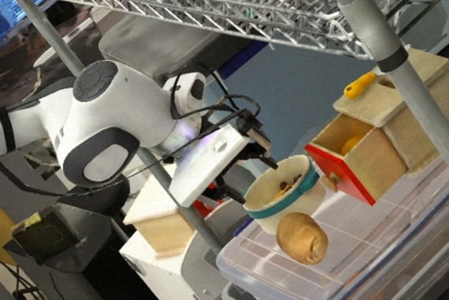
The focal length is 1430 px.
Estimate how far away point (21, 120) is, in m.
2.04
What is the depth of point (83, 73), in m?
1.96
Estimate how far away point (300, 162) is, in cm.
223.4
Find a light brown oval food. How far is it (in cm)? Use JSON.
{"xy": [313, 241], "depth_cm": 201.7}
